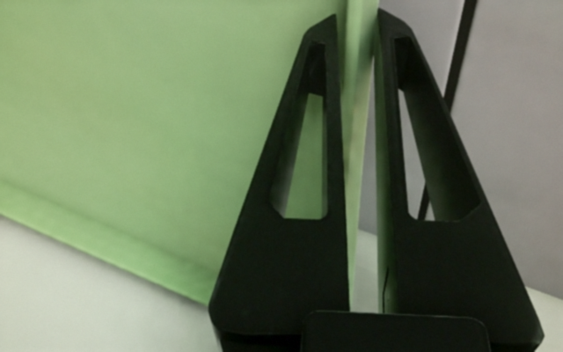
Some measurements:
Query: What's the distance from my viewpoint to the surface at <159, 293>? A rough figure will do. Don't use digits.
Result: twenty-five centimetres
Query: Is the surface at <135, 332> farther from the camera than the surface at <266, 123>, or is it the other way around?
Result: the surface at <135, 332>
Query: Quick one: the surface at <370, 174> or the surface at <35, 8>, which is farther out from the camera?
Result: the surface at <370, 174>
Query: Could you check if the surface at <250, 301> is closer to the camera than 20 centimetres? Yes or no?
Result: yes
